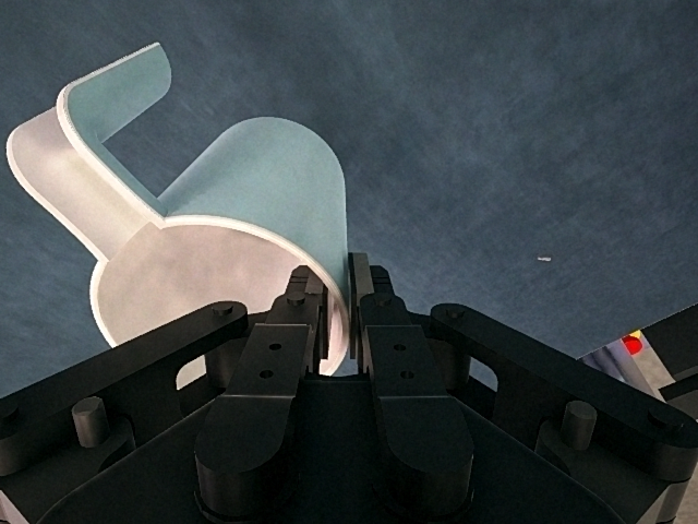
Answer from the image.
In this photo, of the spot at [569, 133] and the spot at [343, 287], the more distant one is the spot at [569, 133].
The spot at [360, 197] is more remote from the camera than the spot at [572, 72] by 5 centimeters.
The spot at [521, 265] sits 31 centimeters from the camera.
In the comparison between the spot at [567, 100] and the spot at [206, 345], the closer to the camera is the spot at [206, 345].
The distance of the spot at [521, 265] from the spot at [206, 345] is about 26 centimeters.
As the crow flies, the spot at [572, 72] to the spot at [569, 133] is 3 centimeters.
